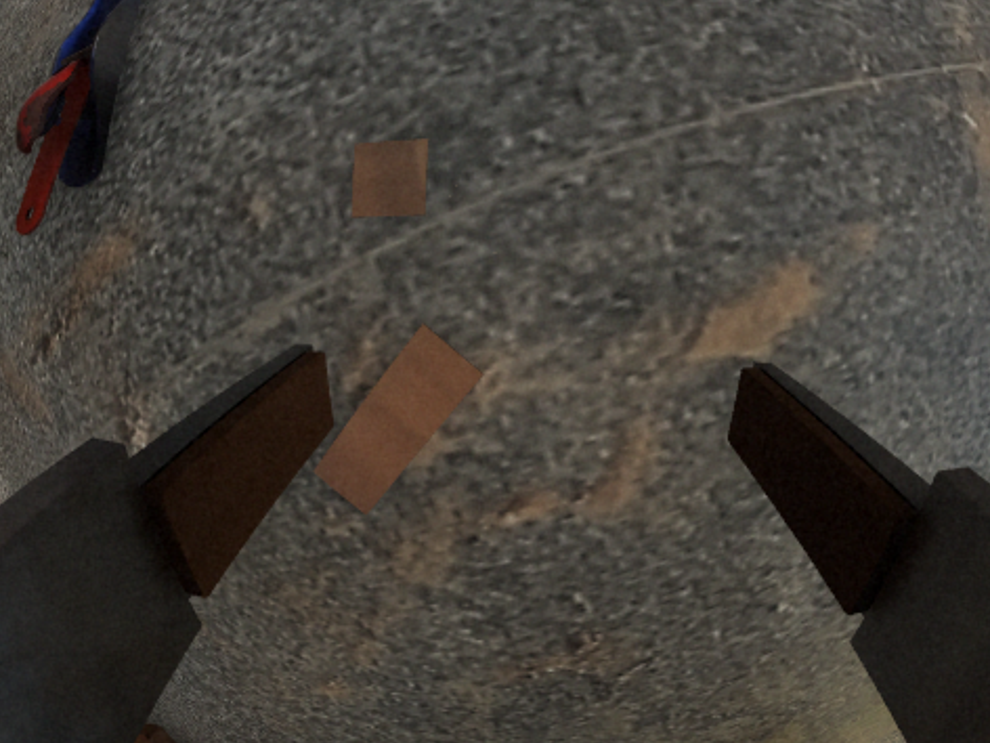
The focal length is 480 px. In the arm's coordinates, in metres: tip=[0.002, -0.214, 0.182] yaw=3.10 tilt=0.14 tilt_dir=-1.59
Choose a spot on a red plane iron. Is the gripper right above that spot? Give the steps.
Red plane iron: at (78, 97)
Where the gripper would land: (533, 327)
Error right in the picture ≈ -0.244 m
Error up in the picture ≈ 0.119 m
Picture right, in the arm's axes = (cos(yaw), sin(yaw)) = (cos(3.10), sin(3.10)) = (-0.999, 0.042)
Picture up, in the arm's axes = (-sin(yaw), cos(yaw)) = (-0.042, -0.999)
Move = error right × picture right + error up × picture up = -0.244 × (-0.999, 0.042) + 0.119 × (-0.042, -0.999) = (0.239, -0.129) m
Target = tip + move = (0.002, -0.214) + (0.239, -0.129) = (0.241, -0.343) m
Length of the move = √(0.239² + (-0.129)²) = 0.272 m
Lined up (within 0.02 m)? 0.272 ≥ 0.02, so no
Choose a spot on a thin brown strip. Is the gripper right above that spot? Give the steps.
Thin brown strip: at (403, 412)
Where the gripper would land: (533, 327)
Error right in the picture ≈ -0.052 m
Error up in the picture ≈ -0.036 m
Picture right, in the arm's axes = (cos(yaw), sin(yaw)) = (cos(3.10), sin(3.10)) = (-0.999, 0.042)
Picture up, in the arm's axes = (-sin(yaw), cos(yaw)) = (-0.042, -0.999)
Move = error right × picture right + error up × picture up = -0.052 × (-0.999, 0.042) + (-0.036) × (-0.042, -0.999) = (0.053, 0.034) m
Target = tip + move = (0.002, -0.214) + (0.053, 0.034) = (0.055, -0.180) m
Length of the move = √(0.053² + 0.034²) = 0.063 m
Lined up (within 0.02 m)? 0.063 ≥ 0.02, so no
